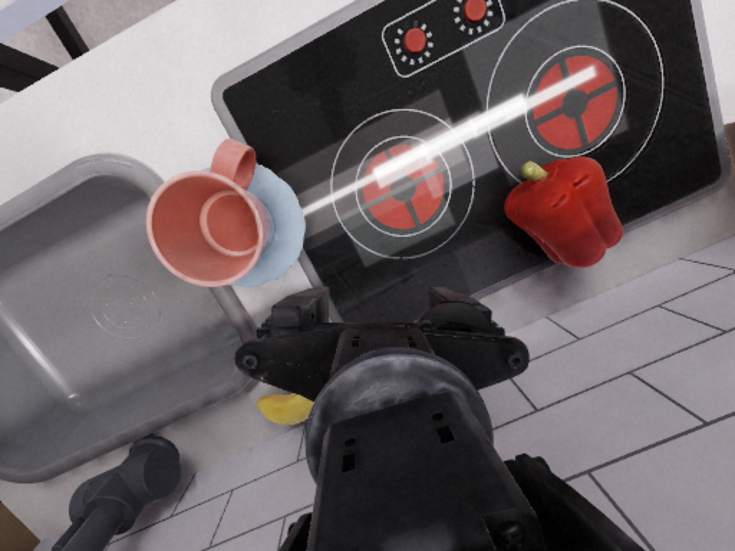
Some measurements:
Depth reading at the red cup? Give it in inches. Approx. 7.5 in.
Depth reading at point (50, 148)? Give it in inches. Approx. 7.7 in.
Depth reading at point (30, 161)? Give it in inches. Approx. 7.7 in.
Depth reading at point (112, 505)? Give it in inches. Approx. 7.9 in.
Checking alignment with the red cup: does the arm go left or right? Left.
